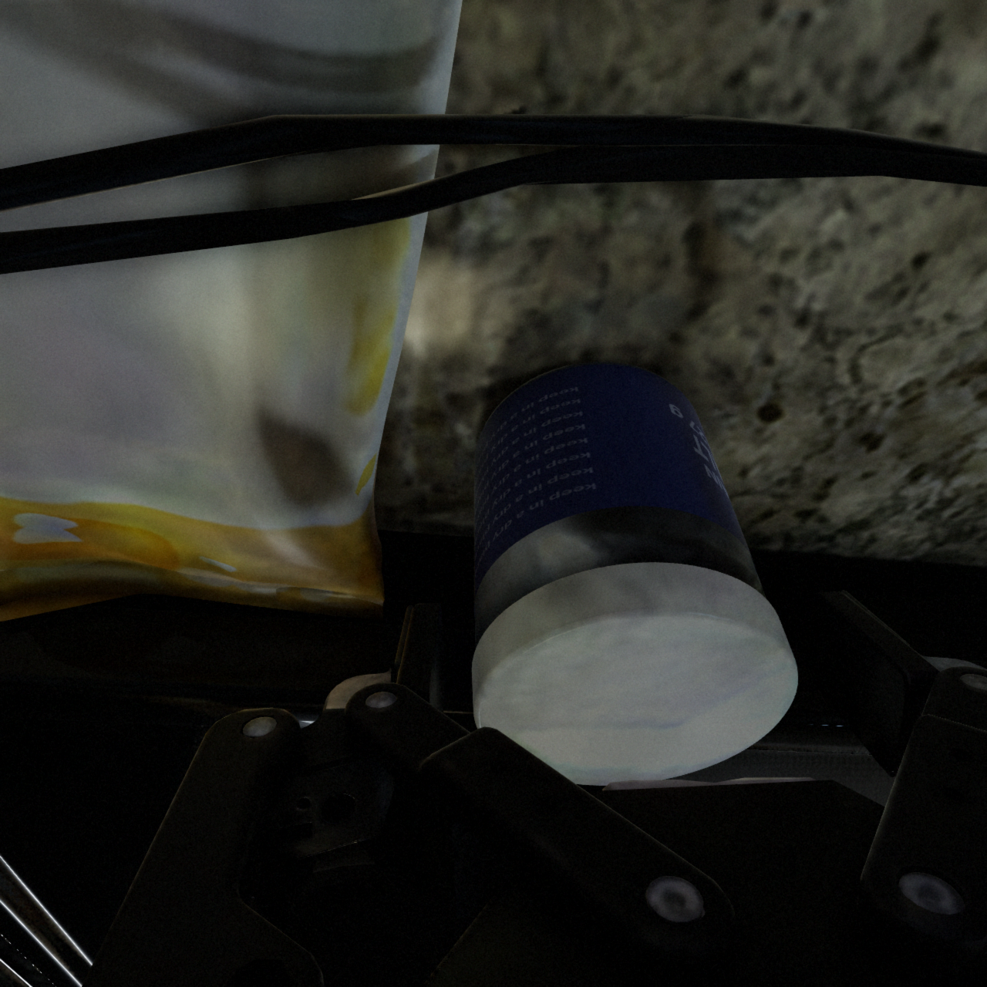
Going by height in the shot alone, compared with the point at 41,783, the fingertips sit higher.
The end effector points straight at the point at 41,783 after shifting 17.0 centimeters left and 6.9 centimeters down.
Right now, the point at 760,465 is 7.2 centimeters from the gripper tips.
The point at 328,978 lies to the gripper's left.
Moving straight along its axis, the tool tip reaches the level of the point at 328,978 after 0.7 centimeters.
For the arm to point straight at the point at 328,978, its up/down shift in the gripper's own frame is 12.5 centimeters down.
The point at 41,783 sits 21.3 centimeters from the camera.
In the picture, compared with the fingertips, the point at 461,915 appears lower.
